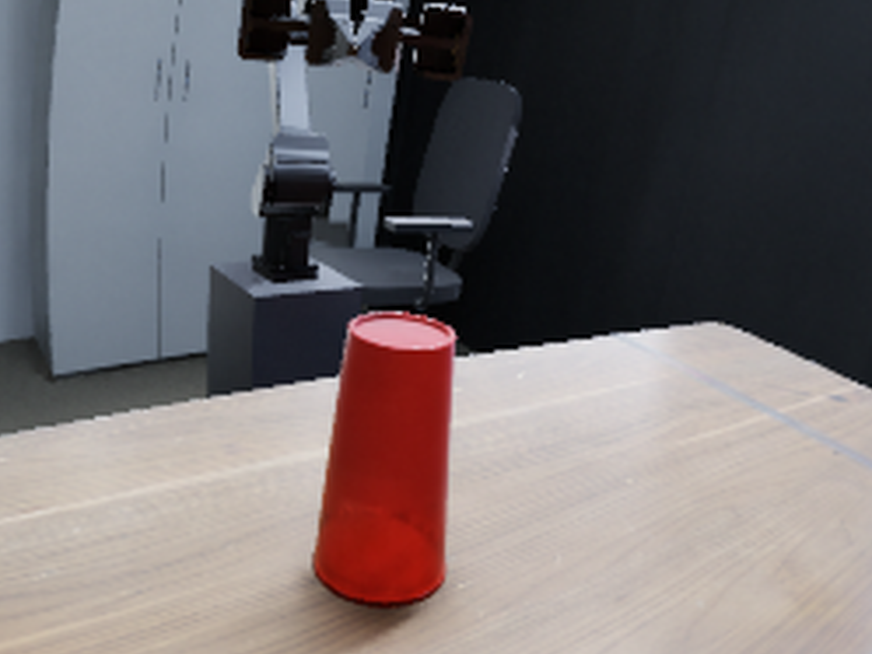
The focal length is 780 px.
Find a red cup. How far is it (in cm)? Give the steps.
Location: (365, 494)
Opposite edges: (378, 607), (388, 311)
Size in the image = √((388 - 378)² + (607 - 311)²) = 296 px
True size ≈ 15.0 cm
Distance from the camera = focal length × true size / size in the image = 780 × 15.0 / 296 = 39.5 cm
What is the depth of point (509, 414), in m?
0.632
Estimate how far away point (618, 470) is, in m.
0.576
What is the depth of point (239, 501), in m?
0.446
